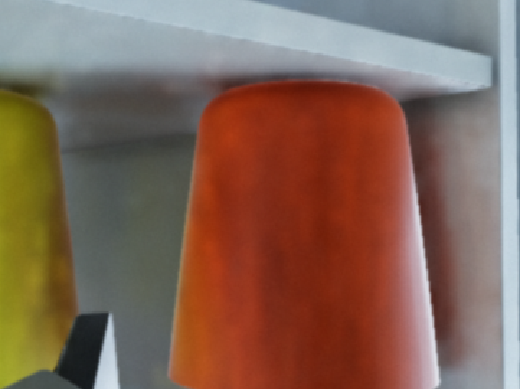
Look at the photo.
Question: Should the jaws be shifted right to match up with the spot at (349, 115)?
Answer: Yes

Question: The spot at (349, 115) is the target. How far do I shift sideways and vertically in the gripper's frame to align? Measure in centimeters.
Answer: right 1.2, then up 2.5

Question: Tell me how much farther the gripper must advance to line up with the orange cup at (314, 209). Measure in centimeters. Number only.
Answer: 5.4

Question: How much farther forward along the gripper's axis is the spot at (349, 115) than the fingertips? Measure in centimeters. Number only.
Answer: 6.7

